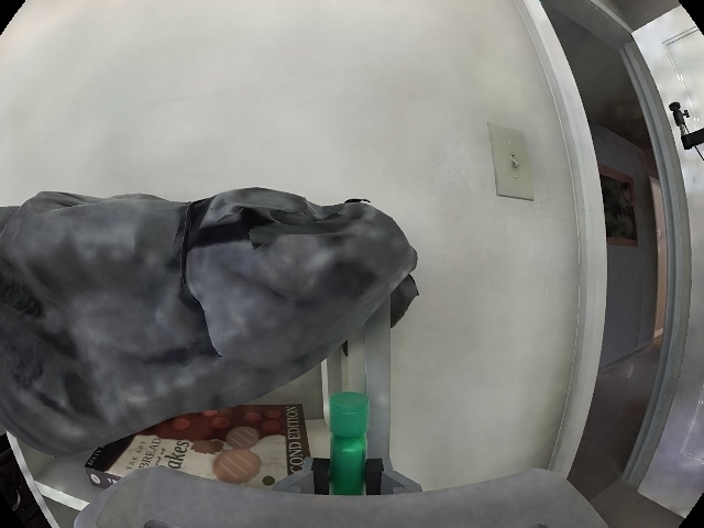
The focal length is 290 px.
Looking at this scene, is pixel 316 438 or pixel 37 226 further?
pixel 316 438

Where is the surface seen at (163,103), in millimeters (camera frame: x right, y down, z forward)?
(-282, -239, 322)

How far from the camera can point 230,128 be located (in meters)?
0.337

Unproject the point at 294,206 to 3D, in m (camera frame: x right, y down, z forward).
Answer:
(-0.031, -0.031, 0.152)

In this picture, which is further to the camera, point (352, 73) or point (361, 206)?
point (352, 73)

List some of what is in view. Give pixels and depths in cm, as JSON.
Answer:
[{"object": "light switch", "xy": [518, 178], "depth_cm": 39.1}, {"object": "grey jacket", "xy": [306, 274], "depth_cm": 10.6}, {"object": "green shampoo bottle", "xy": [351, 473], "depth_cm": 12.9}]

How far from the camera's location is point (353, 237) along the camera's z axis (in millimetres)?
120

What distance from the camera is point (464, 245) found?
38.0 cm

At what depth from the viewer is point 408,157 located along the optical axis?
14.59 inches

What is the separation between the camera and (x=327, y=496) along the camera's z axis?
0.094 meters

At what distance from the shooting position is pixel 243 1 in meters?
0.338

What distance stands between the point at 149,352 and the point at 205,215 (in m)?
0.083

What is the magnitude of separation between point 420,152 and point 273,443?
39.1 centimetres

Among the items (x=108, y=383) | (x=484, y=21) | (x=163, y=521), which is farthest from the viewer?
(x=484, y=21)

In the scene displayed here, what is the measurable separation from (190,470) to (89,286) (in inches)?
6.39

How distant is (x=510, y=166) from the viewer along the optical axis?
0.389m

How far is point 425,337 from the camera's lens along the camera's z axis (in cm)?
36.9

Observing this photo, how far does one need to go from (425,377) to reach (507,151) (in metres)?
0.367
